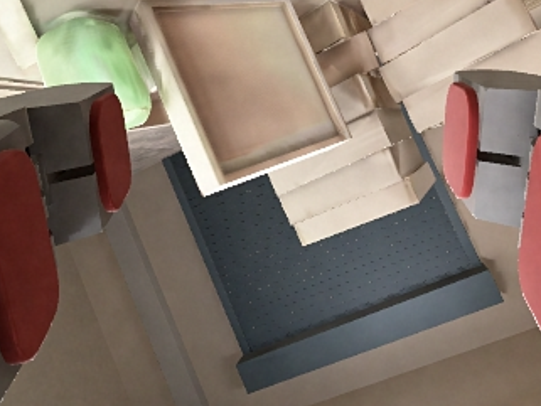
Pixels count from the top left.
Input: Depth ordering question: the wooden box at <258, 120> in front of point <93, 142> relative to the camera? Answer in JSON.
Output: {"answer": false}
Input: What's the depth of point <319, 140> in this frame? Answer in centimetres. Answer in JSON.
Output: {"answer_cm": 53.2}
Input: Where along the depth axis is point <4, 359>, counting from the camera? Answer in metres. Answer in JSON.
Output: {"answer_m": 0.068}
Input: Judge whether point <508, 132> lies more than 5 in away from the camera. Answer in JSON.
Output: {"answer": false}
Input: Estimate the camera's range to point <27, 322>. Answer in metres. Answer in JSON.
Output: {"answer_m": 0.071}
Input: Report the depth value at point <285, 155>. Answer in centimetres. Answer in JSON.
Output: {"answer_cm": 48.5}
